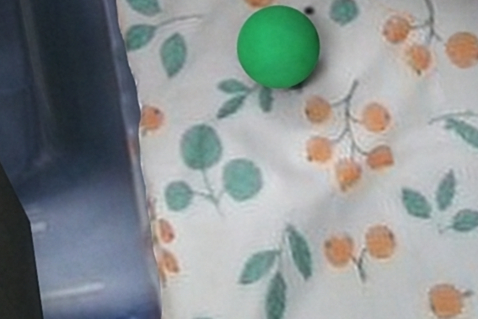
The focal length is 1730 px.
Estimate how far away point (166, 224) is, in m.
1.23
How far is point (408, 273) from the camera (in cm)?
120.6
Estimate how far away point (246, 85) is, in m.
1.27
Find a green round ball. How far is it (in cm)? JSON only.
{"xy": [271, 46], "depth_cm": 122.4}
